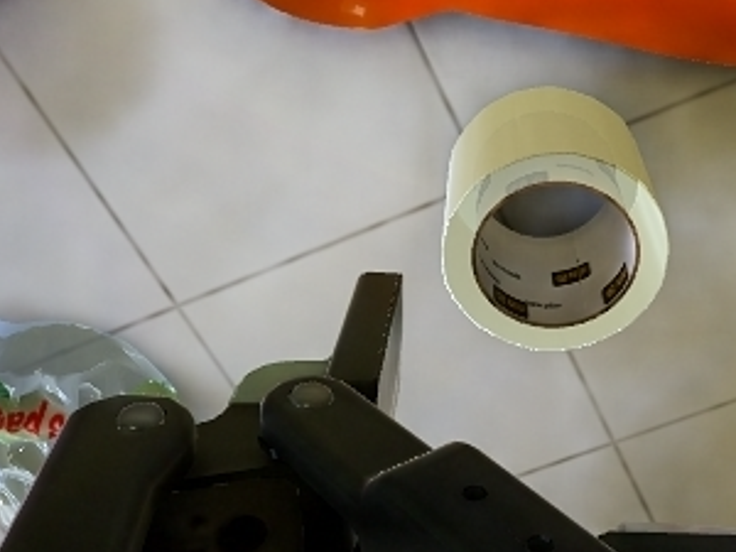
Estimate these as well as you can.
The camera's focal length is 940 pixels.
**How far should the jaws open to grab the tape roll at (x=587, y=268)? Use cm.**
Approximately 5.5 centimeters

